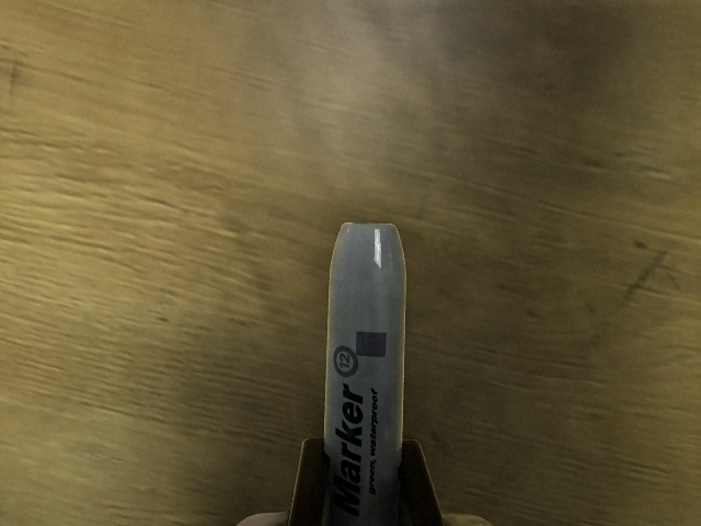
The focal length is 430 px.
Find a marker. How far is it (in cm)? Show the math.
Position in the image: (371, 358)
Edge pixels: (326, 373), (404, 375)
Apparent span = sqrt((404 - 326)^2 + (375 - 373)^2) = 78 px
Actual span ≈ 1.9 cm
Distance = focal length * actual span / apparent span = 430 * 1.9 / 78 = 10.5 cm
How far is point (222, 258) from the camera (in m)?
0.16
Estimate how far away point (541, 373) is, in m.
0.17
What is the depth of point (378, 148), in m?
0.16
